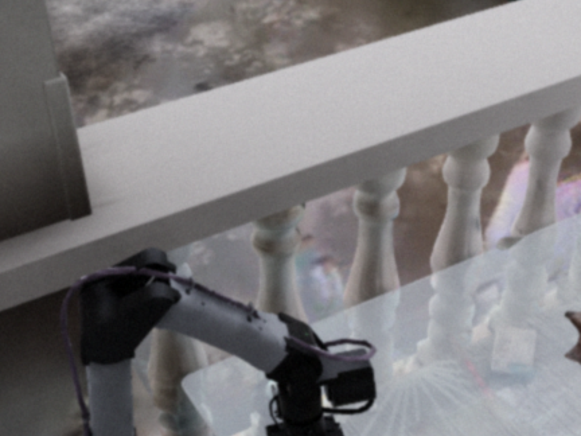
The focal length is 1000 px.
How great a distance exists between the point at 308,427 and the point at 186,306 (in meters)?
0.283

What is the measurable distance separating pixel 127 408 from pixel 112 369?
0.080 meters

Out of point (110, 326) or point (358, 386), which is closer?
point (110, 326)

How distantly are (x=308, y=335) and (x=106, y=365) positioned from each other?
10.23 inches

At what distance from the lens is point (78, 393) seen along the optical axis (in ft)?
4.137

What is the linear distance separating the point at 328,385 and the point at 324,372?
0.84 inches

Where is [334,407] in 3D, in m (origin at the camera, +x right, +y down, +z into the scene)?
(0.058, 0.252, 1.323)

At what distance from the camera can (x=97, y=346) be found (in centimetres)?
115.1

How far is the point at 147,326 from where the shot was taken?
114.7cm

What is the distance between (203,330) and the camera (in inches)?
47.04

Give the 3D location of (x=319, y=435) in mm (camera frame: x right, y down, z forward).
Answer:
(39, 295, 1348)

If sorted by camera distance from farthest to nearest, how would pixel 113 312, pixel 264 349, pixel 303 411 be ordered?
pixel 303 411, pixel 264 349, pixel 113 312

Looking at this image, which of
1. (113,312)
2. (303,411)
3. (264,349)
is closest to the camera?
(113,312)

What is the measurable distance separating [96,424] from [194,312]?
0.707 feet

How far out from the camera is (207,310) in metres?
1.180

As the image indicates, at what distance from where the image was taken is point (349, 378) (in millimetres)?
1307

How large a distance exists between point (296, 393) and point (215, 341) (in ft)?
0.454

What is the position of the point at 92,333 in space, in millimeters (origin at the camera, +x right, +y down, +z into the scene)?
(-225, 131, 1137)

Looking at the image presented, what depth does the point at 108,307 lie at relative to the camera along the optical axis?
1.148 m

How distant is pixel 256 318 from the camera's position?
1.229 meters

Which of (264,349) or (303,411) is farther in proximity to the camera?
(303,411)

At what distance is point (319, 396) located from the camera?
1317mm

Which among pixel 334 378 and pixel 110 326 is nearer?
pixel 110 326
